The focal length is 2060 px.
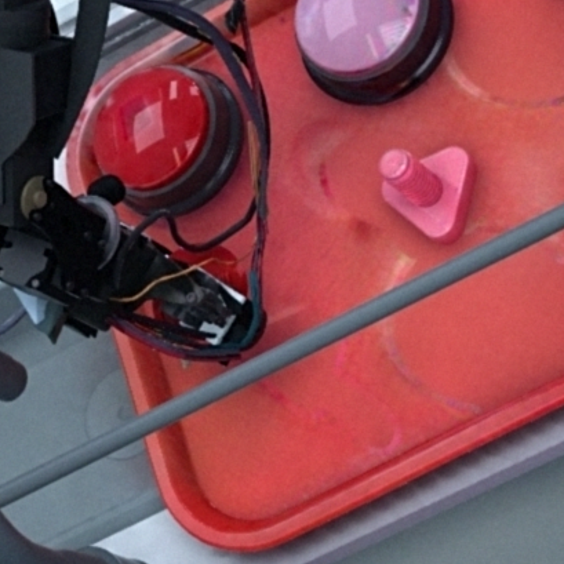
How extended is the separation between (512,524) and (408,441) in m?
0.10

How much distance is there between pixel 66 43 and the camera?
880 mm

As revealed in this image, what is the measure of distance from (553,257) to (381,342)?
0.325 feet

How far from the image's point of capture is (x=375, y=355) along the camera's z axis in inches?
41.40

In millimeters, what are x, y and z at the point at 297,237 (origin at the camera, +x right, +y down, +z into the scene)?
(8, -23, 1093)

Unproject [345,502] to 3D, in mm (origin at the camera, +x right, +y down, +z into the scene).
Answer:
(31, 109, 1019)

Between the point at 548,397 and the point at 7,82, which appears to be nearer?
the point at 7,82

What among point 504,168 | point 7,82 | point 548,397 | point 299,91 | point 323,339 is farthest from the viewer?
point 299,91

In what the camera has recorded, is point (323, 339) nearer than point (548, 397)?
Yes

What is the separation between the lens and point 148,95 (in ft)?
3.66

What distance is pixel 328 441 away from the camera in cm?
104.9

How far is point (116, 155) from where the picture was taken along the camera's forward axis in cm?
111.5

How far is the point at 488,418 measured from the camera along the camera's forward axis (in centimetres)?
99.7

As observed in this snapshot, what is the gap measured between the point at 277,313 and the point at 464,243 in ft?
0.35

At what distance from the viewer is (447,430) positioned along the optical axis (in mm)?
1021

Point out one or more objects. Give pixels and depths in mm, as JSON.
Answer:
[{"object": "pink button", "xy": [400, 3], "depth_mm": 1063}, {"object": "pink toy bolt", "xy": [435, 200], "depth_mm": 1043}, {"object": "red button", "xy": [193, 145], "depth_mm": 1098}]

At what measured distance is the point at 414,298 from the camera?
0.80 metres

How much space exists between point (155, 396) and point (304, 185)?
138 mm
